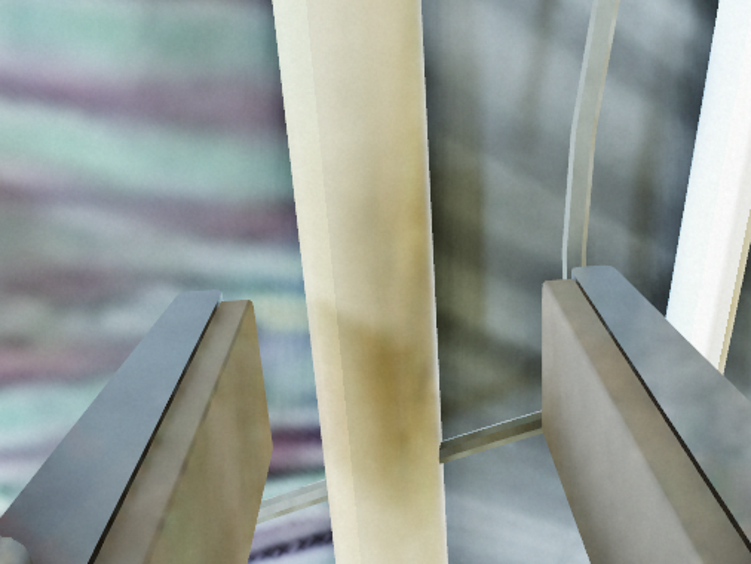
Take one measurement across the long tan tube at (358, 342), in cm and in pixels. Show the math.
Actual size: about 1.5 cm
Opposite edges: (311, 345), (437, 339)
Size in pixels = sqrt((437 - 311)^2 + (345 - 339)^2) = 126 px
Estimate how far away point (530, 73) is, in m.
0.098
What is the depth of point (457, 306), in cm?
10.9
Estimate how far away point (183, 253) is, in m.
0.104
